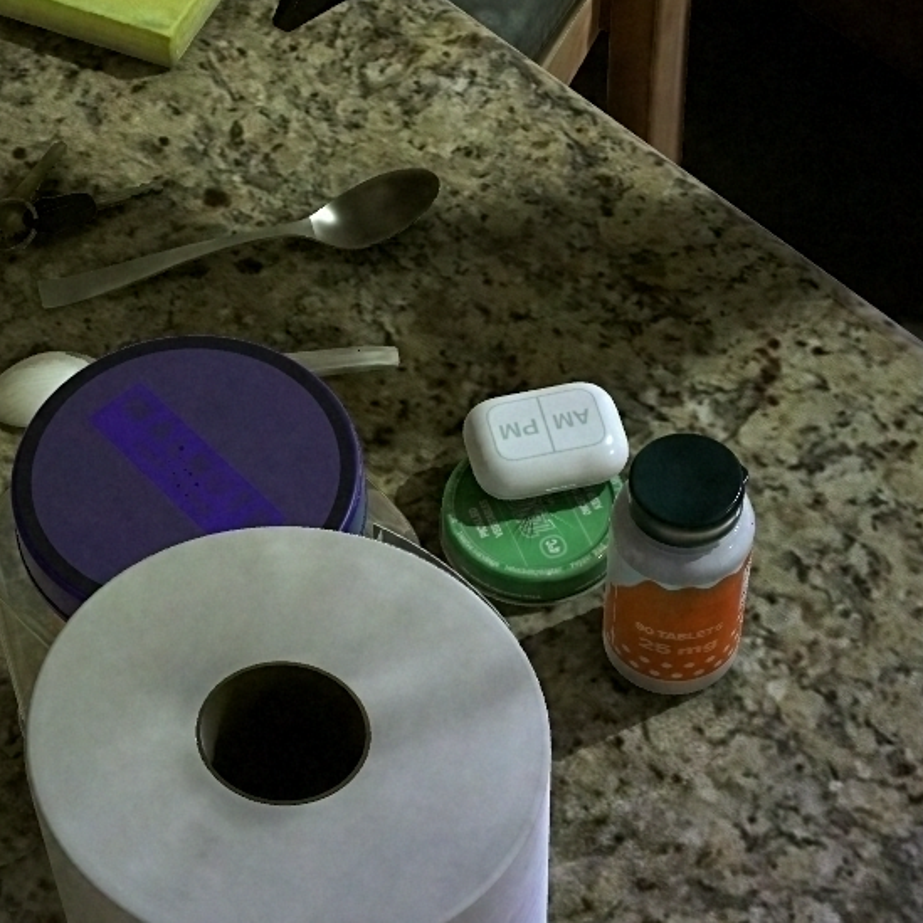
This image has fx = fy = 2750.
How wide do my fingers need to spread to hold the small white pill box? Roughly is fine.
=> ~4 cm
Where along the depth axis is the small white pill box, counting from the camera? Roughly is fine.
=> ~105 cm
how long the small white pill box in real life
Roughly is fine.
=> ~6 cm
